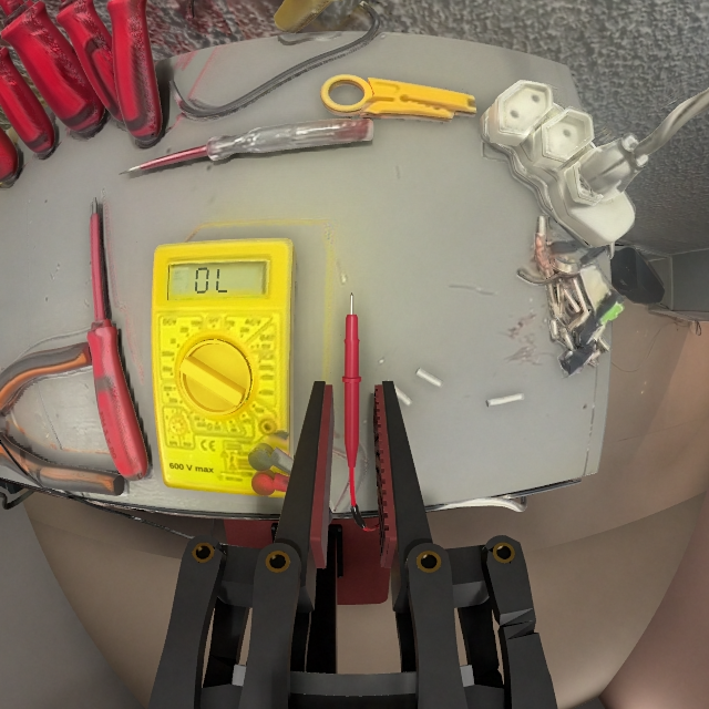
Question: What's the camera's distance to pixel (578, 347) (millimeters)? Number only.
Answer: 185

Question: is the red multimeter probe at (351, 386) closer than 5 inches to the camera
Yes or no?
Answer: no

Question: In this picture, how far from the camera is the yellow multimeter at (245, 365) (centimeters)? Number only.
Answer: 15.5

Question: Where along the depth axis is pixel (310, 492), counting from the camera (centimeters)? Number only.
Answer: 9.6

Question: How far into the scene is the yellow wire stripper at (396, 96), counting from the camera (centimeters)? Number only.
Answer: 15.7

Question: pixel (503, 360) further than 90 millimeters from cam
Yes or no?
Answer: yes

